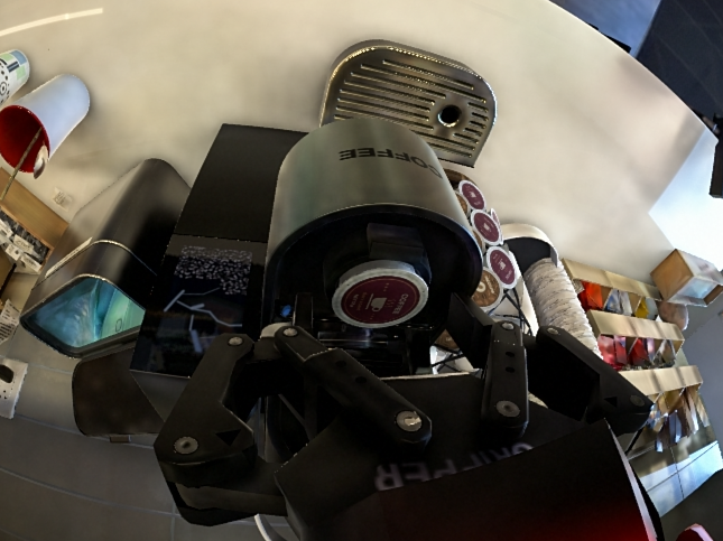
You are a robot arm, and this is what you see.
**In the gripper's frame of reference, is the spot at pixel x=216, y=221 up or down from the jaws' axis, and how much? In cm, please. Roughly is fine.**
2 cm up

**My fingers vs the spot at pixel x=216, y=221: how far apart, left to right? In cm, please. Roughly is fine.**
11 cm left

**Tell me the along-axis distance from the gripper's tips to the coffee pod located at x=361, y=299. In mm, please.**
6 mm

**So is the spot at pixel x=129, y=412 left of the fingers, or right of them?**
left

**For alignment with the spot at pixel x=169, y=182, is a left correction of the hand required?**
yes

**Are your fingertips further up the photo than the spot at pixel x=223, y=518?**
yes

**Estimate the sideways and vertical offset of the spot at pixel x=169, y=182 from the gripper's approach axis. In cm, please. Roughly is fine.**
22 cm left, then 5 cm up

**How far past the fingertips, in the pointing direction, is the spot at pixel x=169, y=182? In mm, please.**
300 mm

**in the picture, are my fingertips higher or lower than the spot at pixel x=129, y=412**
higher

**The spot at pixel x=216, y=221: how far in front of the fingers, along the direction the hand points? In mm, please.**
130 mm

